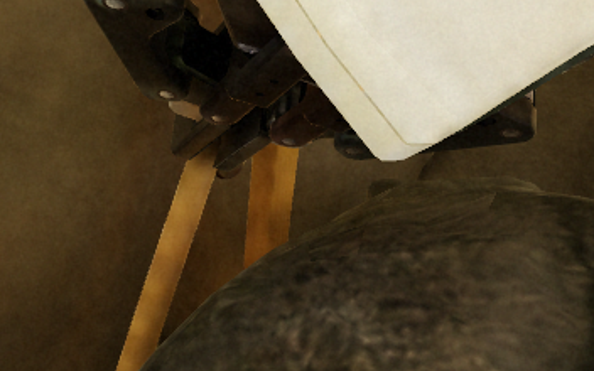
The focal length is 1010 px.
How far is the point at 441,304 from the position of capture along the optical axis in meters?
0.271

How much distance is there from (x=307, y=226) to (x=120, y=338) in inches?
4.60

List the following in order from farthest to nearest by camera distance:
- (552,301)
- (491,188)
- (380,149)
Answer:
(491,188) → (552,301) → (380,149)

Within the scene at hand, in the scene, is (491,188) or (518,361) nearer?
(518,361)

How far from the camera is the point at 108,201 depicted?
1.126 feet

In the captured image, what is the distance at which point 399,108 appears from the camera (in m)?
0.122

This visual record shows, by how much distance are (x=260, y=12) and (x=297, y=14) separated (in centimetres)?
11.3

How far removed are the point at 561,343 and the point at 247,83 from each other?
107 millimetres

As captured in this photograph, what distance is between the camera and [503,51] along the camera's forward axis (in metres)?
0.121

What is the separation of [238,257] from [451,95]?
1.024ft

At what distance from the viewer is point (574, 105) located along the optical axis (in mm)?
532

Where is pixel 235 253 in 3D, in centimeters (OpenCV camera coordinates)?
(-2.6, 2.8, 42.4)

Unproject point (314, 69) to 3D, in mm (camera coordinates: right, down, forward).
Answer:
(2, -15, 128)

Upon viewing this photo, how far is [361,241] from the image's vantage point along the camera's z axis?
30.1 cm

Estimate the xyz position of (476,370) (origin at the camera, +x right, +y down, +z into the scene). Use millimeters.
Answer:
(45, 46, 255)

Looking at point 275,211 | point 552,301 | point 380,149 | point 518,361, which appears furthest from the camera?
point 275,211

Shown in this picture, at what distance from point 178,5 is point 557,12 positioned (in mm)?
126

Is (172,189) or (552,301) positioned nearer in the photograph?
(552,301)

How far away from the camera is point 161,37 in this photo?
256 millimetres

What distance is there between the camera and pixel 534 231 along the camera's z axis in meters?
0.309

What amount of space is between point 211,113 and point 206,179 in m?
0.050

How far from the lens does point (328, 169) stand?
1.491ft

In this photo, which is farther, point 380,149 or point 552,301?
point 552,301
